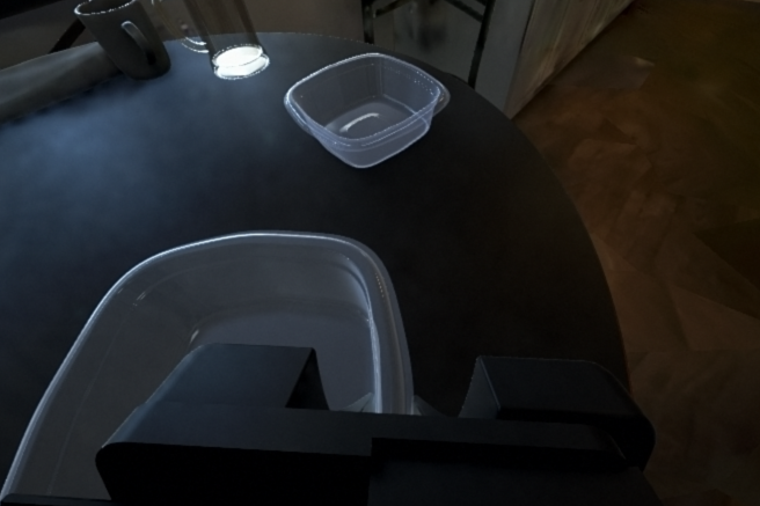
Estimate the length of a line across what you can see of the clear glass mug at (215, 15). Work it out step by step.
Physical size ≈ 13.3 cm
Edge pixels: (171, 33), (245, 4)
Size in pixels = √((245 − 171)² + (33 − 4)²) = 79 px
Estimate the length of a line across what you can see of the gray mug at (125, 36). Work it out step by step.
Physical size ≈ 9.0 cm
Edge pixels: (105, 52), (149, 18)
Size in pixels = √((149 − 105)² + (52 − 18)²) = 56 px
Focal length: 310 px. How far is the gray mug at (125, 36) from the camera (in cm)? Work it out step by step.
Distance = focal length × physical size / size in pixels = 310 × 9.0 / 56 = 49.8 cm
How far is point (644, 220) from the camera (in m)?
1.19
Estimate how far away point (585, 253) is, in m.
0.29
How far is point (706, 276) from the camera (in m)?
1.04
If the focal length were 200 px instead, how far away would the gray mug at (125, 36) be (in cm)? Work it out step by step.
Distance = focal length × physical size / size in pixels = 200 × 9.0 / 56 = 32.1 cm
